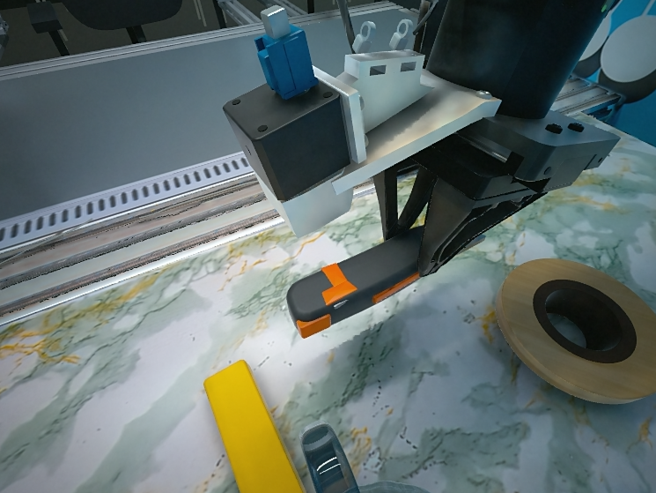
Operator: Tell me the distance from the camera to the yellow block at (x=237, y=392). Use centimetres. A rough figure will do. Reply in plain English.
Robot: About 19 cm from the camera.
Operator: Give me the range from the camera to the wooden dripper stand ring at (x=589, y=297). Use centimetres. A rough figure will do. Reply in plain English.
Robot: Depth: 22 cm.
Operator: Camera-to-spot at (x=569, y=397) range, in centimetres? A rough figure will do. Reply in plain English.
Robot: The camera is 21 cm from the spot at (x=569, y=397).
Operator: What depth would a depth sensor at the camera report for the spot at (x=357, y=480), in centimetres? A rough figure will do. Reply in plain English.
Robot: About 18 cm.
